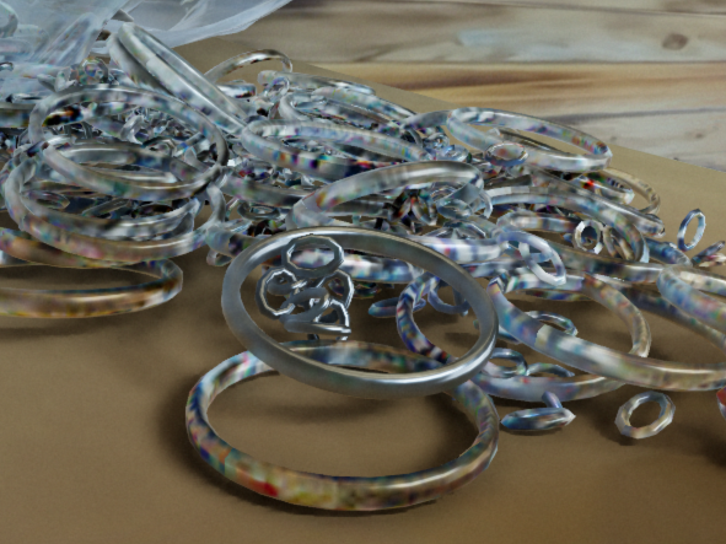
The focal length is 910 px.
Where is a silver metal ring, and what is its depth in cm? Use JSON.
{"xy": [478, 302], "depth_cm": 8.3}
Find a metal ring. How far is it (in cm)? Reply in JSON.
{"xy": [424, 491], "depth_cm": 6.2}
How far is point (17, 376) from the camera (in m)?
0.08
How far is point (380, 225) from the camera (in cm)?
11.8
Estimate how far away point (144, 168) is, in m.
0.12
